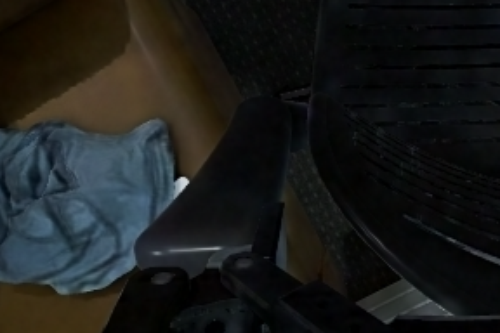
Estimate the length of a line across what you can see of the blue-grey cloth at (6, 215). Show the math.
Actual size ≈ 21.3 cm
Edges: (6, 128), (7, 282)
Size in the image = √((7 - 6)² + (282 - 128)²) = 154 px
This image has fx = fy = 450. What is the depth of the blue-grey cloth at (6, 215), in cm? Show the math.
Depth = focal length × actual size / size in the image = 450 × 21.3 / 154 = 62.2 cm
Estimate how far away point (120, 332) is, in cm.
8.8
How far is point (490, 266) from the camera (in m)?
0.239
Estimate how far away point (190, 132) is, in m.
0.637
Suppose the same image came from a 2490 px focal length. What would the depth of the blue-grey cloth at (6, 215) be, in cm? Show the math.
Depth = focal length × actual size / size in the image = 2490 × 21.3 / 154 = 344.4 cm
